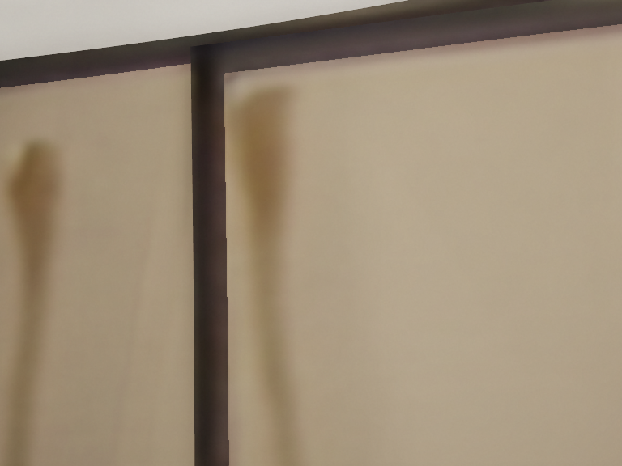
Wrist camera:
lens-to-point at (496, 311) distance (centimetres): 12.8
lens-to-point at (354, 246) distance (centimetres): 13.4
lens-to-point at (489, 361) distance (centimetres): 12.7
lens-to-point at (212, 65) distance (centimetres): 14.6
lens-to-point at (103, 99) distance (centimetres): 15.3
